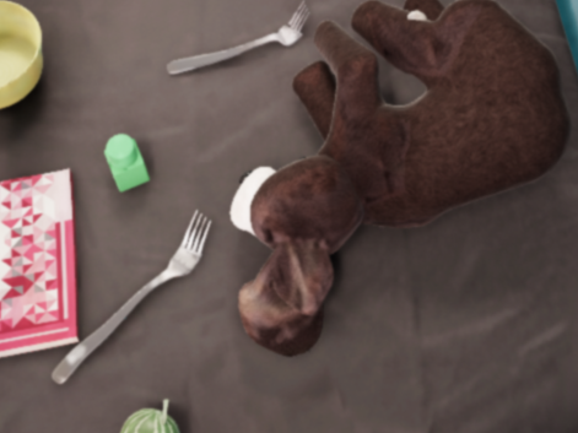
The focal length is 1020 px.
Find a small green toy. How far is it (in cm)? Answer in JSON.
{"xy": [133, 174], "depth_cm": 94.8}
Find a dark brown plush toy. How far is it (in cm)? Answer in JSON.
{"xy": [428, 150], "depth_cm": 84.2}
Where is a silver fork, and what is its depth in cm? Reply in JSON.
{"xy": [184, 259], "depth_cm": 92.2}
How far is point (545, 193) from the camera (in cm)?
93.6
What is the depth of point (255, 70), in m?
1.023
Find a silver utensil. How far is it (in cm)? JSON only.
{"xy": [289, 37], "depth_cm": 103.6}
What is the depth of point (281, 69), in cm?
102.1
